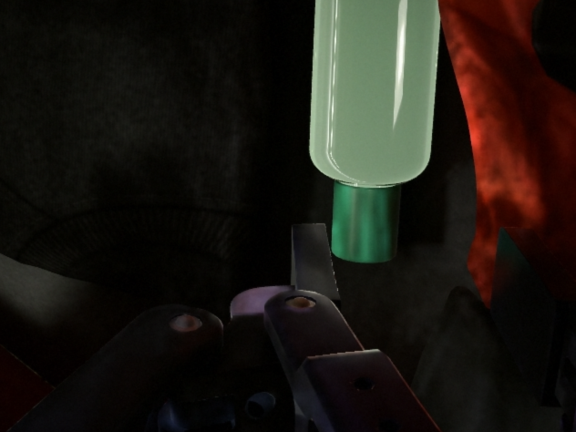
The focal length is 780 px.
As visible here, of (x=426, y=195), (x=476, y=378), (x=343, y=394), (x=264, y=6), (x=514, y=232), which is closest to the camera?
(x=343, y=394)

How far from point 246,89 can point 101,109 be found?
1.95 inches

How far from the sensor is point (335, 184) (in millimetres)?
259

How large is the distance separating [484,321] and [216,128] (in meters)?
0.114

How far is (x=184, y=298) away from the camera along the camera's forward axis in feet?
0.897

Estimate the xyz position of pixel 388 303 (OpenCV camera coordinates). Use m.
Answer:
(0.037, 0.032, 0.284)

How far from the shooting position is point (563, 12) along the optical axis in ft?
0.651

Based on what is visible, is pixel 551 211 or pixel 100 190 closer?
pixel 551 211

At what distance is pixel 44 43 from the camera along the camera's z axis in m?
0.258

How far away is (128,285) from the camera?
0.277 metres

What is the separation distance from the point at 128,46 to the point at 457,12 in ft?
0.354

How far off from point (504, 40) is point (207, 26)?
0.311 ft

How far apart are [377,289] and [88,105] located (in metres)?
0.120

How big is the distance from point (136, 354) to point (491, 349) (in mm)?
98

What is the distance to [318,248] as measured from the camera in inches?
6.06

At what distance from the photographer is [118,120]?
10.17 inches

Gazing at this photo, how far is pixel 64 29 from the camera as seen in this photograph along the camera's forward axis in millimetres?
255

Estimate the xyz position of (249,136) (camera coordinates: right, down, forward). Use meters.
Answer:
(-0.013, -0.026, 0.256)

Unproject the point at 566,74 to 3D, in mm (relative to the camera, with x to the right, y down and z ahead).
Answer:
(69, -35, 194)

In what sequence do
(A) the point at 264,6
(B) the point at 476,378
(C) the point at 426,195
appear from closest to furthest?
(B) the point at 476,378 < (A) the point at 264,6 < (C) the point at 426,195

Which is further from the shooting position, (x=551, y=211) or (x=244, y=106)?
(x=244, y=106)

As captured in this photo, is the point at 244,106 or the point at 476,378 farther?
the point at 244,106

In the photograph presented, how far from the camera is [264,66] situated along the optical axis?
25.2cm
